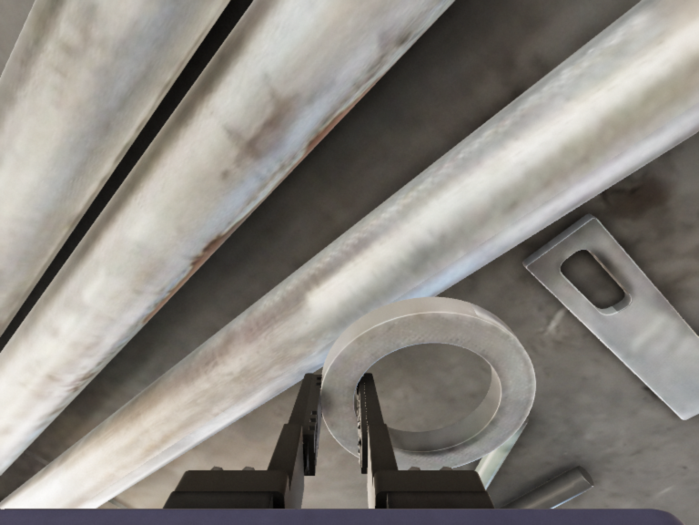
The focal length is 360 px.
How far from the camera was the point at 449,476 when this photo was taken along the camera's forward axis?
8.7 centimetres

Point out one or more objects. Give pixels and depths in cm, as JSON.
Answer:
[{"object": "steel pipe", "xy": [636, 86], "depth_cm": 12.3}, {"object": "dark grey marker", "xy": [557, 496], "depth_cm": 27.2}, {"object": "steel ring", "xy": [469, 334], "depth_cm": 13.3}, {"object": "flat steel plate", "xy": [672, 372], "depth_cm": 22.4}]

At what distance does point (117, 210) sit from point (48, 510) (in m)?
0.130

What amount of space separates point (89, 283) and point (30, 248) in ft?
0.145

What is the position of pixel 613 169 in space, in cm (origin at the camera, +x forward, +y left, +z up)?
(13.6, -10.0, 3.5)

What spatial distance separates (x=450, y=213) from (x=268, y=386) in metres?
0.136

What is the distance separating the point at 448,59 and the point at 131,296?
198 mm

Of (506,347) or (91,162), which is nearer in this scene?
(506,347)

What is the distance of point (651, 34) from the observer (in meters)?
0.122

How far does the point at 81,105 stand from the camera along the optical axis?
14.9 cm

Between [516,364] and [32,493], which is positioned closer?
[516,364]

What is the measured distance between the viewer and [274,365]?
0.192m

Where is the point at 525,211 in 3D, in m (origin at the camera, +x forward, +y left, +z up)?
(0.144, -0.071, 0.020)

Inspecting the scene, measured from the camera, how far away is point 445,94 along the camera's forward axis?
17.8 centimetres

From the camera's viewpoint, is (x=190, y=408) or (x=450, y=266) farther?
(x=190, y=408)

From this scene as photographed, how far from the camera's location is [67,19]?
0.132 m

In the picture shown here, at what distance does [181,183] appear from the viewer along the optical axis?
6.04 inches

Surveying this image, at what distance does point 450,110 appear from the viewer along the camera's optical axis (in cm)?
18.1
